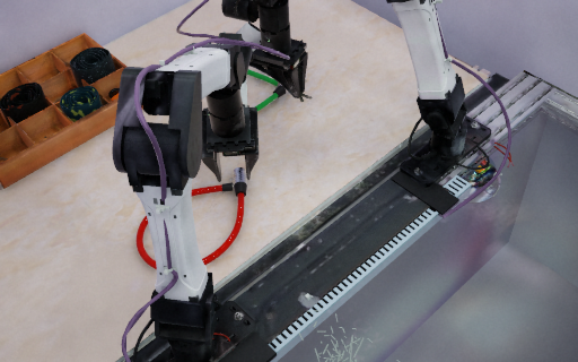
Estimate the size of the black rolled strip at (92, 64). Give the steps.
Real span ≈ 8.8 cm
Edges: (72, 72), (111, 58)
Span in the image = √((111 − 72)² + (72 − 58)²) = 41 px
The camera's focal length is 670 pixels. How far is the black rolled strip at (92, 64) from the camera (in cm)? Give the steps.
Depth = focal length × real span / span in the image = 670 × 8.8 / 41 = 143.8 cm
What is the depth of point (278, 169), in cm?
128.1
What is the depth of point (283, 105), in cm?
140.5
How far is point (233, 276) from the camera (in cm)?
113.2
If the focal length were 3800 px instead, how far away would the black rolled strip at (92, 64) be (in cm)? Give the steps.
Depth = focal length × real span / span in the image = 3800 × 8.8 / 41 = 815.6 cm
